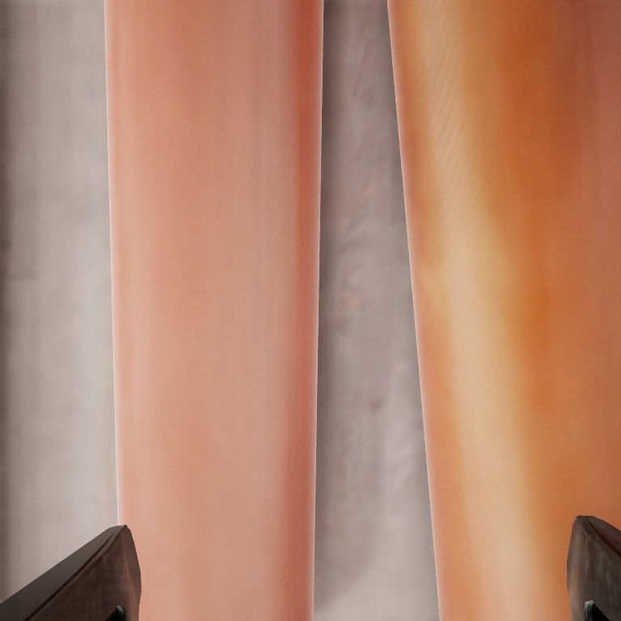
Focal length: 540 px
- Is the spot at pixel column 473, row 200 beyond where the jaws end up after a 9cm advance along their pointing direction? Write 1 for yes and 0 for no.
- 0
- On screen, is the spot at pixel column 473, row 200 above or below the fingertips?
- above
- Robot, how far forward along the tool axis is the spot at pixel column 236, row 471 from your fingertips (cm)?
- around 4.0cm
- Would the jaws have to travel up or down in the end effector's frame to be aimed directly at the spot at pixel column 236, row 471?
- down
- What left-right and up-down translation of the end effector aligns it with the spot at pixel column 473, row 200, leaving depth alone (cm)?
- right 2.9cm / up 4.9cm
